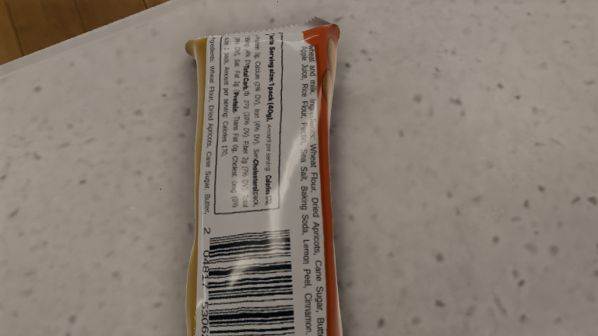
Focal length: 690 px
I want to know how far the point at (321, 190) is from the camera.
It's roughly 18.9 cm from the lens.
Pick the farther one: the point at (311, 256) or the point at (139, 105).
I'd go with the point at (139, 105).
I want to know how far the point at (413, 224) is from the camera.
Roughly 21.1 cm.
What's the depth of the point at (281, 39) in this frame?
20.5 cm from the camera.
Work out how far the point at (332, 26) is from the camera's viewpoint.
That's 21.2 cm.
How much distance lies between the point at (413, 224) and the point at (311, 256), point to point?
Estimated: 4.2 cm.
